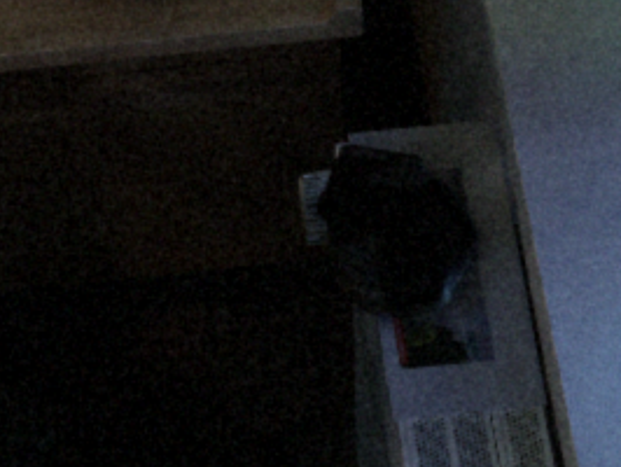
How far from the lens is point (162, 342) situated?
3.544m

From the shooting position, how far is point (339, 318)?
3.558 meters

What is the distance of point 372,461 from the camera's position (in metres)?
3.023

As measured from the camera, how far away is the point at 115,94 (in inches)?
129.31

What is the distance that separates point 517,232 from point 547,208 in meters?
0.220

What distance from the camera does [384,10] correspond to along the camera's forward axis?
3.836 metres

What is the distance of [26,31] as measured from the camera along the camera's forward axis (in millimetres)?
2867

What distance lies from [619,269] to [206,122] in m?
0.812

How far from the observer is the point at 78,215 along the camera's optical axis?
339.9 cm

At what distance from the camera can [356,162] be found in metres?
2.852

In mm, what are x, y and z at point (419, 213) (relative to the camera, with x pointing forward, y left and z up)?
(2798, -88, 16)

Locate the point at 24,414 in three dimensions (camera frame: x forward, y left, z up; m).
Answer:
(2.559, 0.212, -0.134)

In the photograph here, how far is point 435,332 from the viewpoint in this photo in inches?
108.83

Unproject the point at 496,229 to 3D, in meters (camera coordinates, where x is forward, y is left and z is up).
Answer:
(2.832, -0.153, 0.003)
